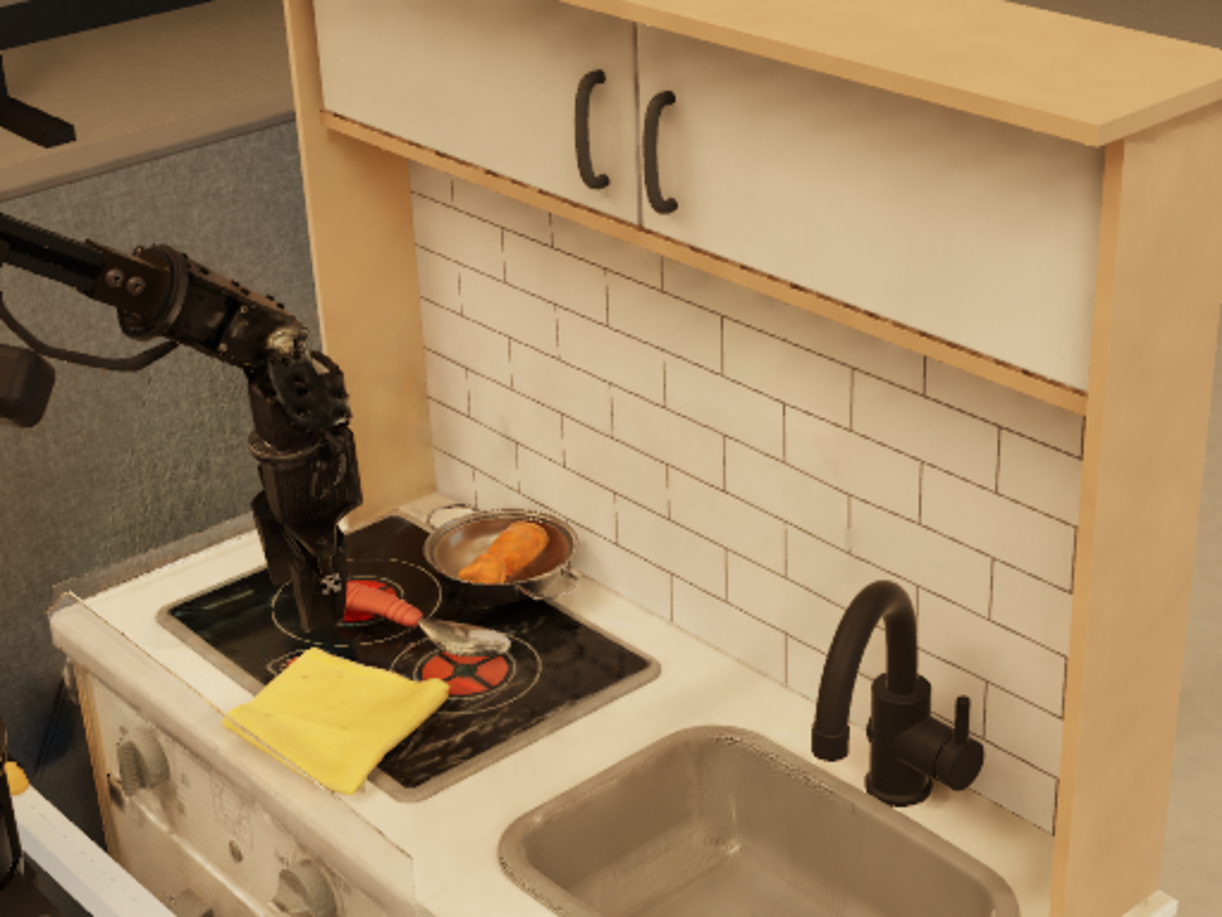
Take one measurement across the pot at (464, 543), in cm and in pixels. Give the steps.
Physical span ≈ 9.5 cm
Edge pixels: (422, 549), (569, 560)
Span in the image = √((569 - 422)² + (560 - 549)²) = 147 px
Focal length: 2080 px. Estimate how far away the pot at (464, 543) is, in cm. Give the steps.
Depth = focal length × physical span / span in the image = 2080 × 9.5 / 147 = 134.4 cm
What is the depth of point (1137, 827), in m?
1.016
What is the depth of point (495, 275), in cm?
132.1
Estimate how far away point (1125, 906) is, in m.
1.036
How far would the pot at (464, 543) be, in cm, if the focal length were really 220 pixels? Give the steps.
Depth = focal length × physical span / span in the image = 220 × 9.5 / 147 = 14.2 cm
